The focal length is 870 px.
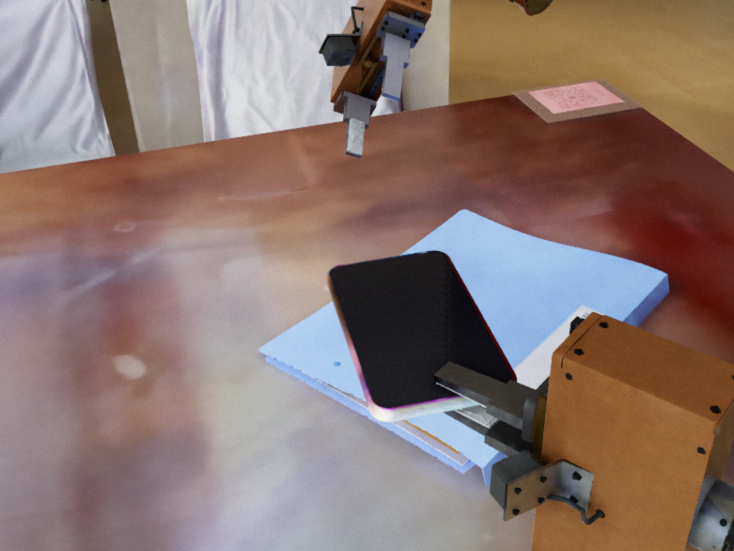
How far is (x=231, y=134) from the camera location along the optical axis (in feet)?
5.63

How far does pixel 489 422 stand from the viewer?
1.634ft

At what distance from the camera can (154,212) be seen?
0.98 meters

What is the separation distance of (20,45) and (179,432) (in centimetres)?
126.2

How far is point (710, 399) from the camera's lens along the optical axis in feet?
1.27

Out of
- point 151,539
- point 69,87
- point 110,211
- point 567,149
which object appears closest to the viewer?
point 151,539

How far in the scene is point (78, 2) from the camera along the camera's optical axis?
1.70m

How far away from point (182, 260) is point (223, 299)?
86 mm

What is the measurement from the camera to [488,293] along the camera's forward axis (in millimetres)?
808

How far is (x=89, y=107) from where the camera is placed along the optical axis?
5.807 ft

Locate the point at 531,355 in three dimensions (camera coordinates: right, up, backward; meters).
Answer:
(0.137, -0.067, -0.719)

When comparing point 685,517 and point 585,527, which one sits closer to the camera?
point 685,517

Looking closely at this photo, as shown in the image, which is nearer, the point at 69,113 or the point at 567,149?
the point at 567,149

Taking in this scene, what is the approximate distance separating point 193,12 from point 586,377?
1392 mm

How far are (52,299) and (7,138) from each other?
3.385ft

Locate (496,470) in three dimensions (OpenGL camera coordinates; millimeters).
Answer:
(67, -101, -445)

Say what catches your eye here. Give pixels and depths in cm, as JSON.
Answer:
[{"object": "smartphone", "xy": [435, 321], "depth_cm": 56.2}, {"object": "pink rectangular card", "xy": [562, 104], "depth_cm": 118.7}]

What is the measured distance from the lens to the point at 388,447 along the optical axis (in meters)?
0.67
